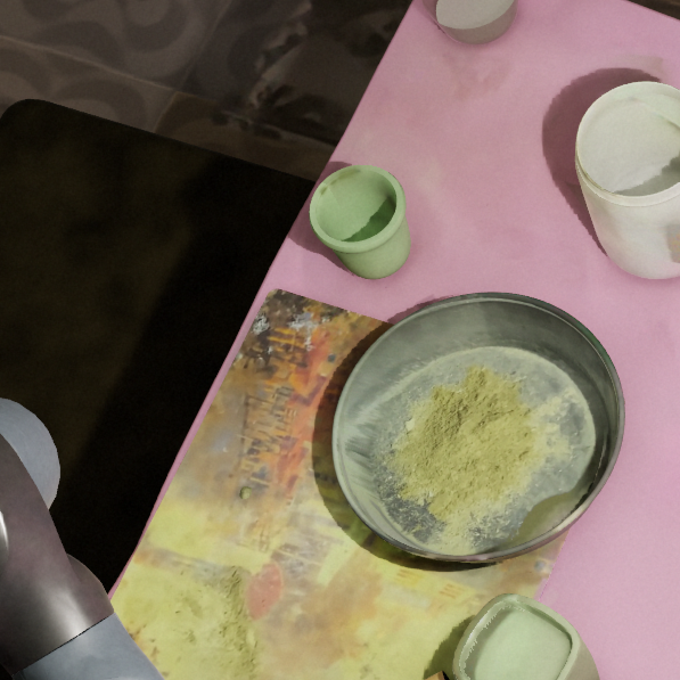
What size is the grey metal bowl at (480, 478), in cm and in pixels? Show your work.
True size ≈ 22.3 cm
Edges: (332, 427), (624, 427)
Size in the image = 624 − 332 = 292 px
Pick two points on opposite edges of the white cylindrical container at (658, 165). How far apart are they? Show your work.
True size ≈ 15.8 cm
Edges: (628, 83), (676, 276)
Size in the image = √((676 − 628)² + (276 − 83)²) = 199 px
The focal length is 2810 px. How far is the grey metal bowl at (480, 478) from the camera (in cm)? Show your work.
Distance = focal length × true size ÷ size in the image = 2810 × 22.3 ÷ 292 = 214.6 cm
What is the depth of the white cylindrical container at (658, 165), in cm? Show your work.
Distance = focal length × true size ÷ size in the image = 2810 × 15.8 ÷ 199 = 223.1 cm
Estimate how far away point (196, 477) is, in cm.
219.4
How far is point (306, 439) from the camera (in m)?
2.19
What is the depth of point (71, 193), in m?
2.70
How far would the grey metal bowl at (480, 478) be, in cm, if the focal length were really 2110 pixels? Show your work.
Distance = focal length × true size ÷ size in the image = 2110 × 22.3 ÷ 292 = 161.1 cm
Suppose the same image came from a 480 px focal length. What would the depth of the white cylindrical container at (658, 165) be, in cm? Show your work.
Distance = focal length × true size ÷ size in the image = 480 × 15.8 ÷ 199 = 38.1 cm
